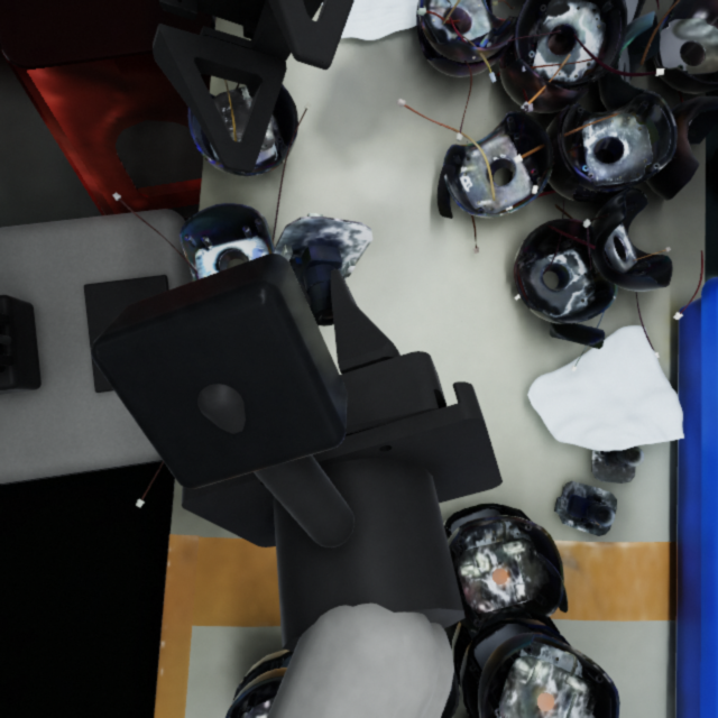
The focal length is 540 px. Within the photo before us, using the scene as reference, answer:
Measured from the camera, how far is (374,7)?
47.9 cm

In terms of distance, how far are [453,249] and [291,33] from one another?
301 mm

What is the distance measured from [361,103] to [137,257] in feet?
2.19

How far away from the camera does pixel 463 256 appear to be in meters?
0.48

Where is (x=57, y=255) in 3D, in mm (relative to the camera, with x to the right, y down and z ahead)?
(-552, -190, 997)

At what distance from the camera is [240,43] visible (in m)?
0.29

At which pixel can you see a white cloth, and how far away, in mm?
[582, 412], 452 mm

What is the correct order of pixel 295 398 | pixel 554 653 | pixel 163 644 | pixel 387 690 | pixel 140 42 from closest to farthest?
pixel 295 398
pixel 387 690
pixel 554 653
pixel 163 644
pixel 140 42

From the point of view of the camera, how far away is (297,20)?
197 millimetres

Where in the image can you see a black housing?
[471, 21]

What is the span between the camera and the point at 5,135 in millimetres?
1207

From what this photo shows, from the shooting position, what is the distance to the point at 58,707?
1.12m

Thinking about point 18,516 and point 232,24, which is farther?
point 18,516

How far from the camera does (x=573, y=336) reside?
17.27 inches

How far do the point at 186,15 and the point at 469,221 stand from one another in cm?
27.8

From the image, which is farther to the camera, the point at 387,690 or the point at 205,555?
the point at 205,555

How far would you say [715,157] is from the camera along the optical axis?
505mm

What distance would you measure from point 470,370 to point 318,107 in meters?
0.27

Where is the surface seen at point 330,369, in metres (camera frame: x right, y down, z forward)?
(-0.007, 0.002, 0.124)
